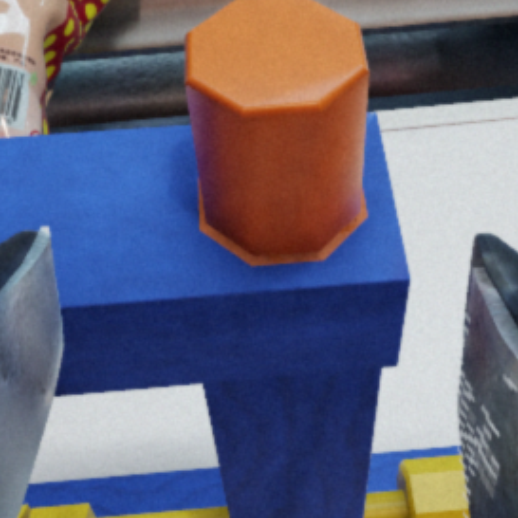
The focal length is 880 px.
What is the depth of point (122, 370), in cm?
11.8
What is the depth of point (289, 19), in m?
0.100
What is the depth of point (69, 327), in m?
0.109
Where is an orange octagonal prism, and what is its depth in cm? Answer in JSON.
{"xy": [266, 171], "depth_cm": 9.7}
